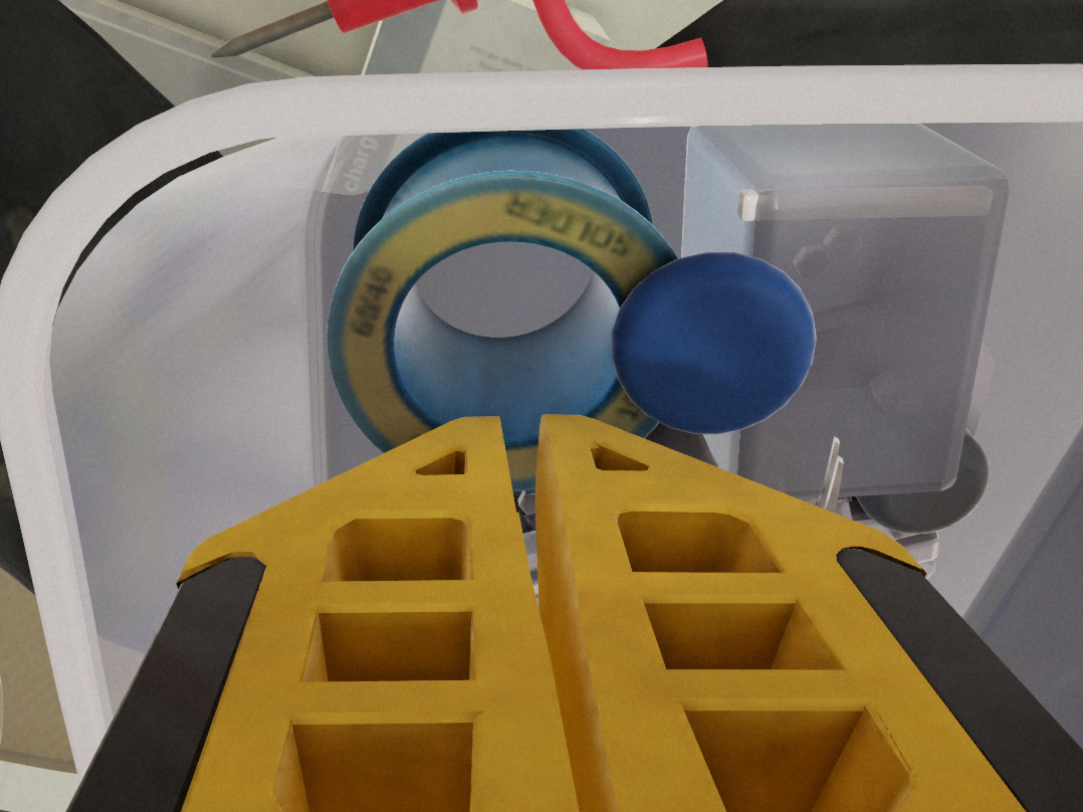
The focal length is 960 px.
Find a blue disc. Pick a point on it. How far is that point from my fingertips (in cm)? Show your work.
Where the fingertips would meet: pixel (517, 442), depth: about 10.2 cm
Blue disc: pixel (682, 360), depth: about 9.9 cm
Forward = object depth - fingertip depth = 9.9 - 10.2 = -0.3 cm
Right of the fingertips: about 1.7 cm
Down from the fingertips: about -0.9 cm
Distance = sqrt(forward^2 + right^2 + down^2) = sqrt((-0.3)^2 + 1.7^2 + (-0.9)^2) = 1.9 cm
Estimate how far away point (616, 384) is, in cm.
10.9
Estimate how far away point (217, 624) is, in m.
0.064
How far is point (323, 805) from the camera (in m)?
0.062
